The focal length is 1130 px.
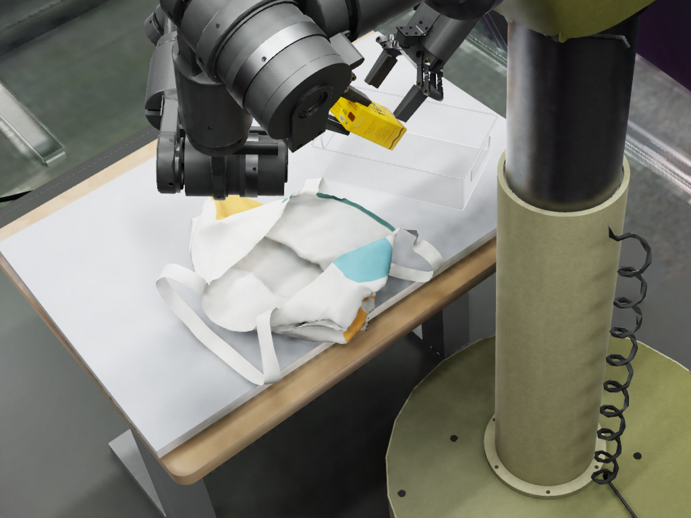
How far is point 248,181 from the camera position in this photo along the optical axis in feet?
3.913

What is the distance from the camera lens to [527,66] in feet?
3.887

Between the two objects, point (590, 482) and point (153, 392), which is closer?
point (153, 392)

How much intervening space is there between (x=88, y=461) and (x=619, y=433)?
1.156 meters

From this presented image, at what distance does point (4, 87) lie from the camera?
124.20 inches

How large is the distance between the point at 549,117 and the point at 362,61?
365 mm

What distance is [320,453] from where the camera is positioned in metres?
2.245

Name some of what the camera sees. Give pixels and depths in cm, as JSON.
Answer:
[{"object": "white tote bag", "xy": [293, 254], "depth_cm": 171.8}]

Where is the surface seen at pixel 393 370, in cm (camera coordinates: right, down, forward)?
(10.1, 23.4, 236.7)

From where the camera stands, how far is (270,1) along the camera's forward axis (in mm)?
867

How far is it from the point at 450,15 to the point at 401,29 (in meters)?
0.595

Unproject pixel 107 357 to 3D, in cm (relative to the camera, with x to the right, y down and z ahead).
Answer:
(-34.3, 14.2, 162.7)

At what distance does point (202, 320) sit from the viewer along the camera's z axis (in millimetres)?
1656

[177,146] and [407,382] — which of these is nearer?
[177,146]

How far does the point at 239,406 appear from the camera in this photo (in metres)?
1.574

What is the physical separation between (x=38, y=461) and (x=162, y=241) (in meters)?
0.762

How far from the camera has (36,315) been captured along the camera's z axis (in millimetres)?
2565

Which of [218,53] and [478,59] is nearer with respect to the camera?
[218,53]
